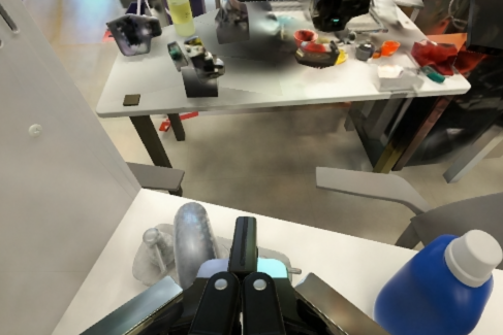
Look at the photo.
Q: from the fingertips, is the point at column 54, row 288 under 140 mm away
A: no
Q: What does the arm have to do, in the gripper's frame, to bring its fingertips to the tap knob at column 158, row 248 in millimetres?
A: Looks like 80 mm left, 70 mm down and 69 mm forward.
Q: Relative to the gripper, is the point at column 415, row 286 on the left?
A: no
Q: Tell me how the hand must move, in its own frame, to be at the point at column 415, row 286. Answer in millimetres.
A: Measured from the fingertips in the end effector's frame, the point at column 415, row 286 lies 118 mm right, 69 mm down and 31 mm forward.
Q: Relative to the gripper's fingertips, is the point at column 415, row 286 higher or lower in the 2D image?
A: The point at column 415, row 286 is lower in the 2D image.
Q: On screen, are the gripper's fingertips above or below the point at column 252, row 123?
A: The gripper's fingertips appear below the point at column 252, row 123 in the camera image.
